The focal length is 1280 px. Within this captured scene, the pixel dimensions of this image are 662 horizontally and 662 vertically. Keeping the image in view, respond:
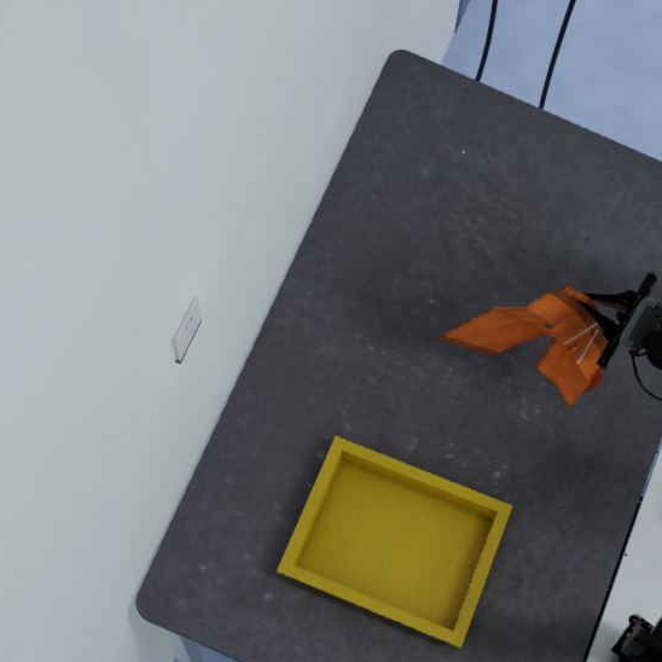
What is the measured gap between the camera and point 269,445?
249.0 cm

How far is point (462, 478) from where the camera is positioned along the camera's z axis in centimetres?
246.9

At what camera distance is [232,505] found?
7.996 feet

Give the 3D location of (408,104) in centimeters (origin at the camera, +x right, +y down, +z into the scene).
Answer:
(17.3, -50.2, 283.1)

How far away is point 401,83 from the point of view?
2.85 m

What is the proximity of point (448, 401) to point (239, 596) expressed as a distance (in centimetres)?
56.0

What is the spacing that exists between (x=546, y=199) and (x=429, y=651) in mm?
994

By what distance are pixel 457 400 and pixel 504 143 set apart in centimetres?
61.9

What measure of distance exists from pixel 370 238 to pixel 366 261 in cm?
5.5

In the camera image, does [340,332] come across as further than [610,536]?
Yes

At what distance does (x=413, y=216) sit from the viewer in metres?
2.71

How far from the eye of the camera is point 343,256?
8.751ft

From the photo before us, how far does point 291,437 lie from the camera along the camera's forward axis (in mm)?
2497

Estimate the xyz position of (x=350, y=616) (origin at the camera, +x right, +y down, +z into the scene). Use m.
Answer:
(0.037, 0.525, 2.354)

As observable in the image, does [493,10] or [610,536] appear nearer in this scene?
[610,536]

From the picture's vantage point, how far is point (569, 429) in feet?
8.26

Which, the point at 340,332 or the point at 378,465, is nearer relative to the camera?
the point at 378,465

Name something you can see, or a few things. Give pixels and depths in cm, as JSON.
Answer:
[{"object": "orange garment", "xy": [578, 378], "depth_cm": 231.6}, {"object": "tub", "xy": [416, 555], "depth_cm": 240.0}]
